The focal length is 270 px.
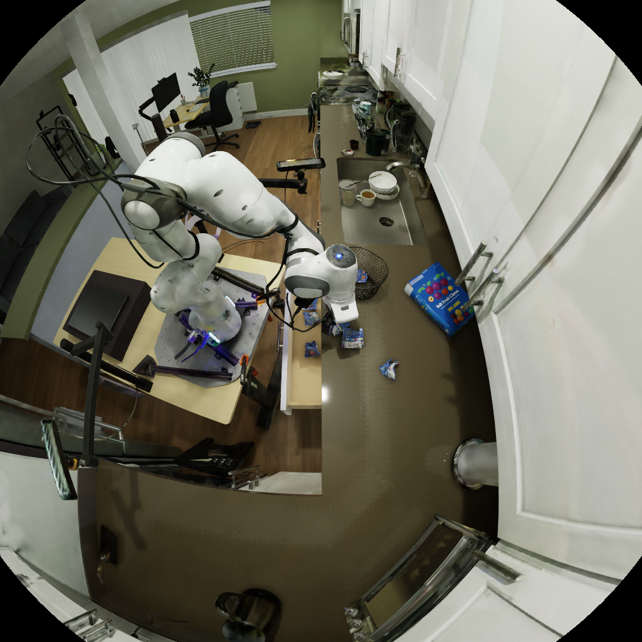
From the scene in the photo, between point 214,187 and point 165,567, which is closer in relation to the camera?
point 214,187

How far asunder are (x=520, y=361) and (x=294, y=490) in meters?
0.86

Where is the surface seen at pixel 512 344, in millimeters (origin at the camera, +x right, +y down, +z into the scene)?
(305, 37, 362)

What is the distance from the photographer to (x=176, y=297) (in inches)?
24.55

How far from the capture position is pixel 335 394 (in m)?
0.85

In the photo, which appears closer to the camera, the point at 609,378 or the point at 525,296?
the point at 609,378

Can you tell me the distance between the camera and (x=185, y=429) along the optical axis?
166.2 cm

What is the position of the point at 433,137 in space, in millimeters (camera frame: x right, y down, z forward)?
(301, -491, 577)

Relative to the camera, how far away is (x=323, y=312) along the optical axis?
0.98 metres

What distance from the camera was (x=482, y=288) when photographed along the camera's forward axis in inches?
15.32

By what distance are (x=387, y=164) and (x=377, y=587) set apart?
2.00 m

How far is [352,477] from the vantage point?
735mm

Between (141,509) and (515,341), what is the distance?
1.18 meters

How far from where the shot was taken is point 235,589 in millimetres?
555

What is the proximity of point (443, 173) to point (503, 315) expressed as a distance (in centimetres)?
40.3

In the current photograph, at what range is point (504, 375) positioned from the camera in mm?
369
